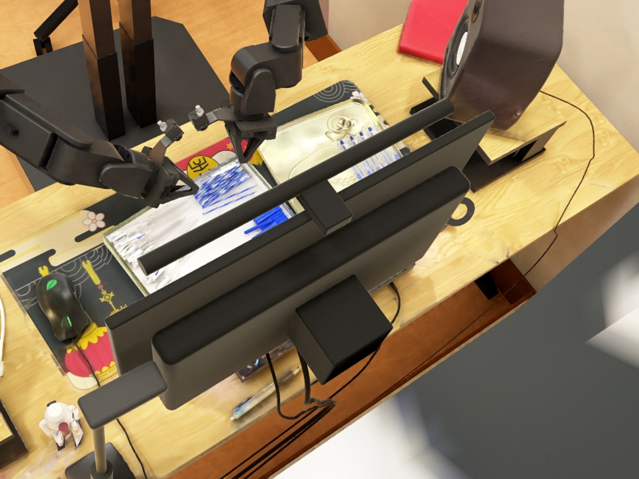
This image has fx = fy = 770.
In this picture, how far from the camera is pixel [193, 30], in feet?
8.6
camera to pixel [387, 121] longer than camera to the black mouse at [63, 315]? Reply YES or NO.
YES
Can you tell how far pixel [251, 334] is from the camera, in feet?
3.2
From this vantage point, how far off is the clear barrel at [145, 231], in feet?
4.5
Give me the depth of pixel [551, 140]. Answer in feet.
5.4
